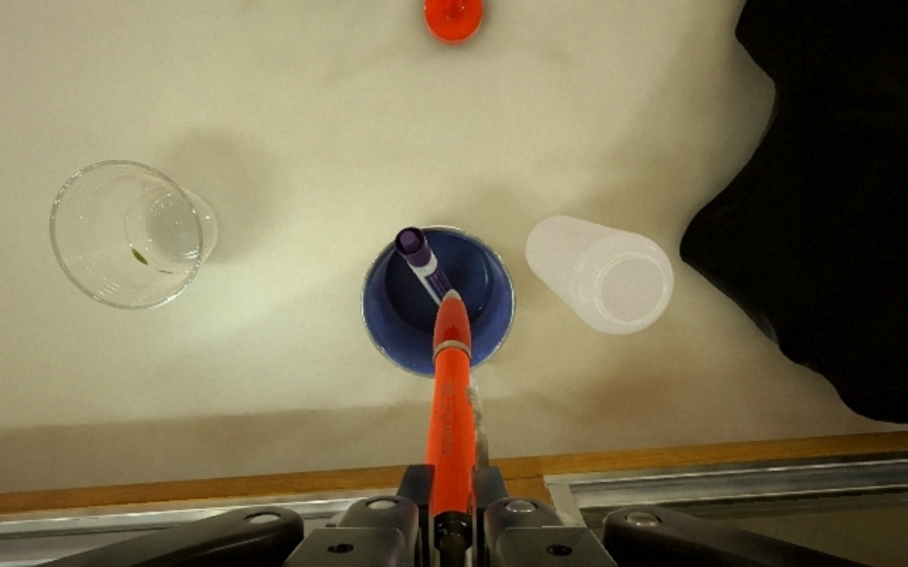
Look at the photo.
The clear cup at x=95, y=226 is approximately 9.6 cm in width.
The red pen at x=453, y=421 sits 14.3 cm from the camera.
